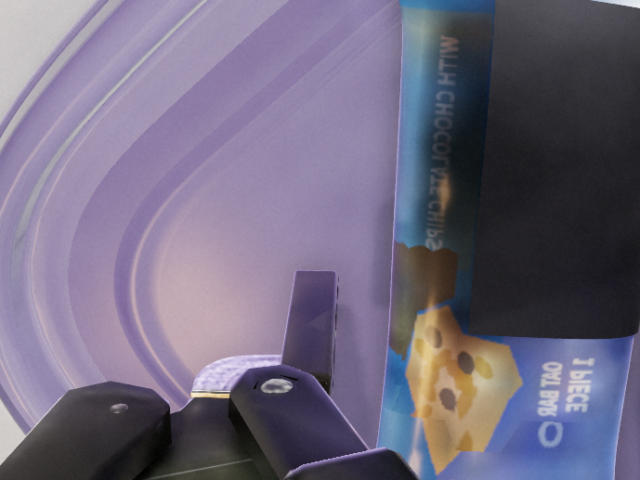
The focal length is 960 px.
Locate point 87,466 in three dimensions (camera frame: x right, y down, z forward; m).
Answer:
(-0.025, 0.024, 0.104)

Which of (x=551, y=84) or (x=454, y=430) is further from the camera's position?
(x=454, y=430)

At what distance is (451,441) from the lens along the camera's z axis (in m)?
0.175

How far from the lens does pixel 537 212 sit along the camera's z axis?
0.155m

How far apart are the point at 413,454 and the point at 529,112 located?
6.8cm

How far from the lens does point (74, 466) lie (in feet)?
0.342

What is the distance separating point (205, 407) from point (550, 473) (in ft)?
0.259

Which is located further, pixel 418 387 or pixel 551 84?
pixel 418 387

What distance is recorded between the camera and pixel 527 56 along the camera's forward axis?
146 mm

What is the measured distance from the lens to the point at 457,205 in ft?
0.510

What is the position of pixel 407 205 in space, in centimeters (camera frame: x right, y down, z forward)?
(1.4, -0.6, 15.9)

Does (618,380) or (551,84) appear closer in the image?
(551,84)

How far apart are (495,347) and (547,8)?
0.059 m

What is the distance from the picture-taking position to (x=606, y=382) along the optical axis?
0.561 ft

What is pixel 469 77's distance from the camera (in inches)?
5.82

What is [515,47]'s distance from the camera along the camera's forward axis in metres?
0.146

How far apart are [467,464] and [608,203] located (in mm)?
56

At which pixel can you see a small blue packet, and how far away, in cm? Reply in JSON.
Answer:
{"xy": [568, 60], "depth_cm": 14.6}
